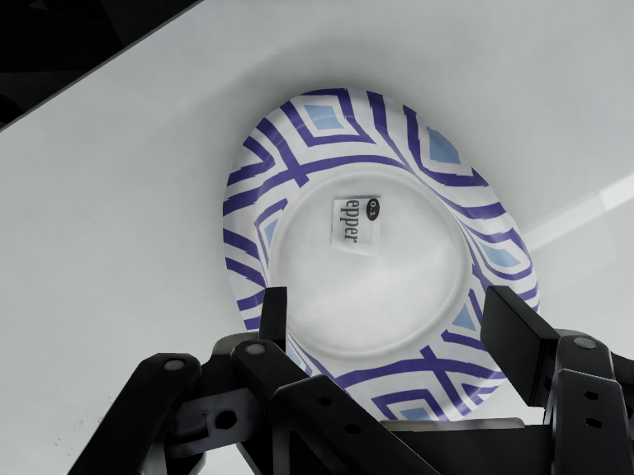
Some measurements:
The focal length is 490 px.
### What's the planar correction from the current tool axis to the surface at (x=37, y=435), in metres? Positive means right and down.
[-0.169, 0.108]

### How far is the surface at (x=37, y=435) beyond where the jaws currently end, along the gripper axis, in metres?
0.072

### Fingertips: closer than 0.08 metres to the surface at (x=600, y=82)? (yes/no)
no

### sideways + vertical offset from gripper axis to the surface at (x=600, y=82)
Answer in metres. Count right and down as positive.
[0.109, -0.074]

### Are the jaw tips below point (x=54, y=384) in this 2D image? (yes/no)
no

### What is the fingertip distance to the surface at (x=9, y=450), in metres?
0.231

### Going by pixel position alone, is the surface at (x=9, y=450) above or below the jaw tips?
below

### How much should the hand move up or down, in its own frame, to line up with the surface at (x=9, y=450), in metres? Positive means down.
0.117

